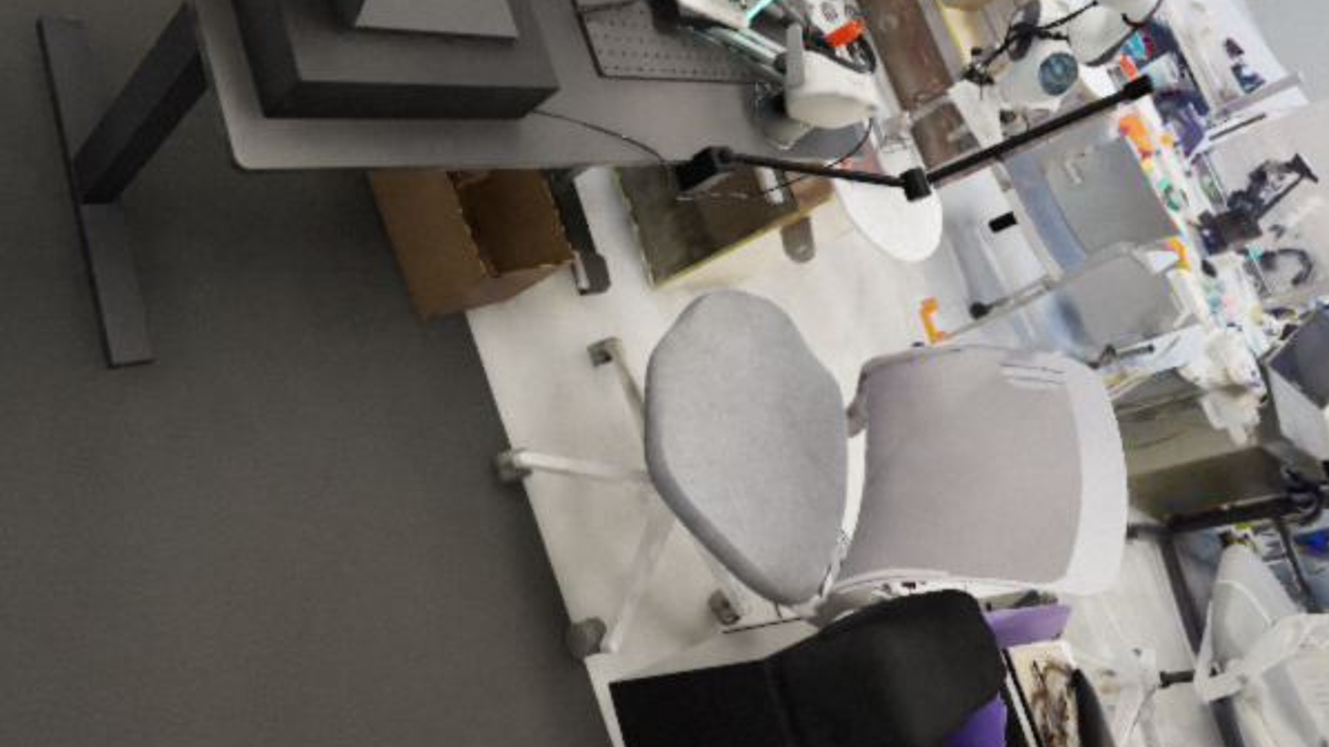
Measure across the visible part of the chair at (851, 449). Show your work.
Real size ≈ 91.3 cm
Opposite edges: (589, 481), (1115, 417)
Apparent size = sqrt((1115 - 589)^2 + (481 - 417)^2) = 530 px
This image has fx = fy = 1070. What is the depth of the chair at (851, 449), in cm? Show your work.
Distance = focal length * real size / apparent size = 1070 * 91.3 / 530 = 184.3 cm
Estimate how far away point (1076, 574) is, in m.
1.566
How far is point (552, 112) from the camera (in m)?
1.453
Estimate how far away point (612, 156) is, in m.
1.499
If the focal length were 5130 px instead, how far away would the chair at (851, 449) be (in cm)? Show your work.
Distance = focal length * real size / apparent size = 5130 * 91.3 / 530 = 883.7 cm
